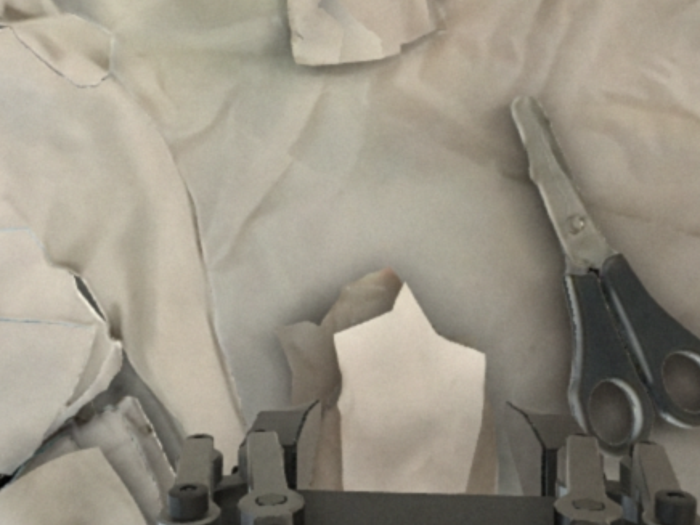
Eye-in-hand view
Q: Tell me how far it is between the small black handled scissors @ column 553, row 175 and the cut cloth @ column 333, row 2. Report lengths in cm. A rough figure will do.
A: 10 cm
Q: What distance is there between the point at column 662, row 296 and the point at column 553, row 55 in cm? A rough figure will do.
A: 10 cm
Q: please estimate depth for the small black handled scissors @ column 553, row 175
Report lengths in cm. A rough figure will do.
A: 28 cm
Q: I'm checking: the cut cloth @ column 333, row 2 further than 20 cm from the camera?
A: yes
Q: Please report the distance between the lens and the point at column 294, row 52. Report lengths in cm. A rough figure will do.
A: 29 cm
Q: Camera distance of the point at column 553, row 55 in cm? A rough figure will do.
A: 29 cm
Q: Find the real distance, not the image one, between the point at column 291, row 36 and the point at column 249, row 137. Report lengths in cm. A rough figure will do.
A: 4 cm
Q: From the viewpoint of this shot, is the point at column 546, row 162 under 10 cm away?
A: no
